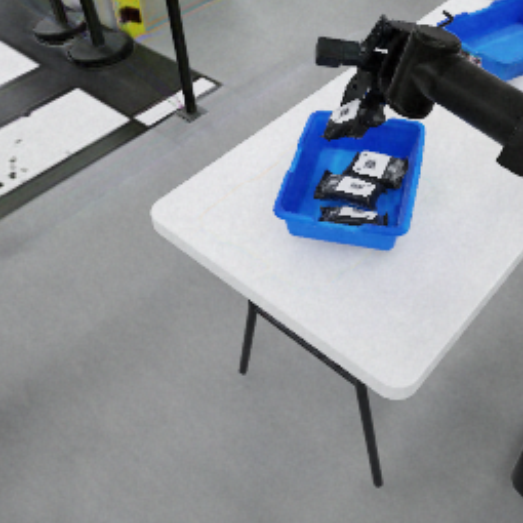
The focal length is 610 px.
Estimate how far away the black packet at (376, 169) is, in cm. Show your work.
Physical size ~ 11.6 cm
Edge pixels: (346, 166), (405, 173)
Apparent size = sqrt((405 - 346)**2 + (173 - 166)**2) = 59 px
Depth = focal length * physical size / apparent size = 610 * 11.6 / 59 = 119.9 cm
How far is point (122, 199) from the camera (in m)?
2.333
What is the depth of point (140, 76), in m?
2.957
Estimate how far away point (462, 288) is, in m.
1.030
